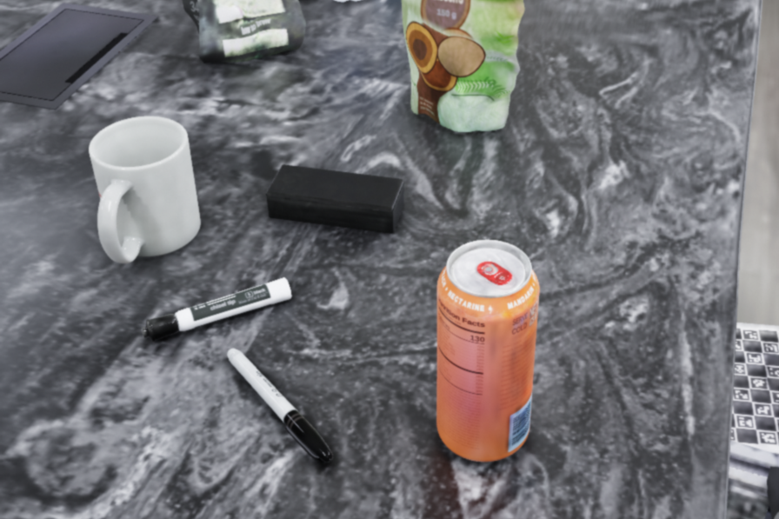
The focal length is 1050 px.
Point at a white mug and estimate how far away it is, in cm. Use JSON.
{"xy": [155, 177], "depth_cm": 87.8}
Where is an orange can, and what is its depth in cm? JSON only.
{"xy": [481, 363], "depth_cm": 67.7}
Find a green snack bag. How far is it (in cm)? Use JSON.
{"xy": [451, 5], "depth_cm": 102.0}
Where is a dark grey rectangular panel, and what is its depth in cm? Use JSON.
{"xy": [79, 31], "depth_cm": 126.3}
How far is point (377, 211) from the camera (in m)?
0.94
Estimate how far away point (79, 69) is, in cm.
119.0
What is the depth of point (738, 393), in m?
1.09
